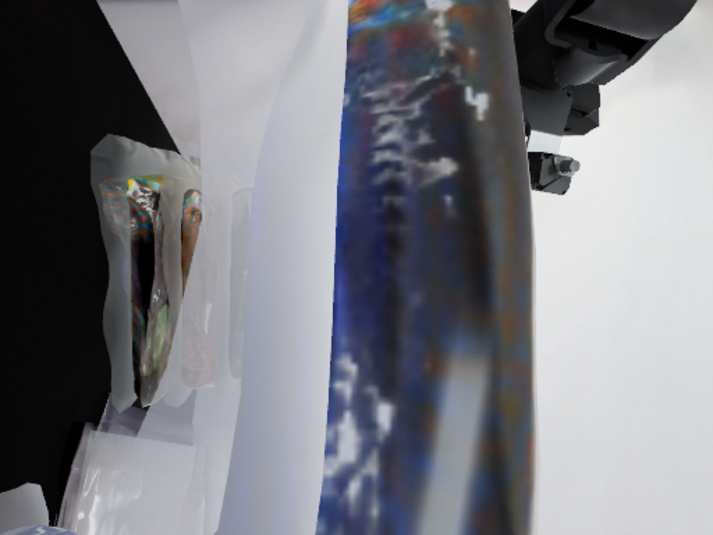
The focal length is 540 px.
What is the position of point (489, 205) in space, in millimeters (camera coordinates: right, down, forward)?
(17, -8, 71)

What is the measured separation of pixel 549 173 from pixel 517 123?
11.73 inches

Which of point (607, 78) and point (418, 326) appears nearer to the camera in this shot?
point (418, 326)

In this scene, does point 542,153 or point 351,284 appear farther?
point 542,153

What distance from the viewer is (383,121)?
0.075 metres

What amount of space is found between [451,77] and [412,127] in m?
0.011

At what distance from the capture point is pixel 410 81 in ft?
0.258

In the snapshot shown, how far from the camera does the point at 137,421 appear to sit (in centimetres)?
51.5

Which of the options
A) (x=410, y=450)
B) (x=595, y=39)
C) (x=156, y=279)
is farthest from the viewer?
(x=156, y=279)

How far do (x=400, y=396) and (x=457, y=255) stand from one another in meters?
0.019

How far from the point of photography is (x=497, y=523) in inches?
2.40

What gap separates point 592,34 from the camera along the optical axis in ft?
1.111

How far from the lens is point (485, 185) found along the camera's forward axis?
71 mm

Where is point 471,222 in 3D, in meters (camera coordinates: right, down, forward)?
(0.015, -0.006, 0.069)

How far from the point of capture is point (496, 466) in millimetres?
63

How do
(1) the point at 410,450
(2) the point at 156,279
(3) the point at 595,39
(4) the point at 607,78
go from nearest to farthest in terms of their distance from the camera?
(1) the point at 410,450 < (3) the point at 595,39 < (4) the point at 607,78 < (2) the point at 156,279

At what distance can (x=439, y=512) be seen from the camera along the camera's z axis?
0.188ft

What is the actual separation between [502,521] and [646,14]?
1.086ft

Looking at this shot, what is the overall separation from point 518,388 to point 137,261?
43.8cm

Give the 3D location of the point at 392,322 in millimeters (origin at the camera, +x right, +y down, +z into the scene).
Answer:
(4, 6, 63)

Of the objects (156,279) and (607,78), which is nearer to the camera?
(607,78)

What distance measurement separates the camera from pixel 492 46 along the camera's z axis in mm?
81
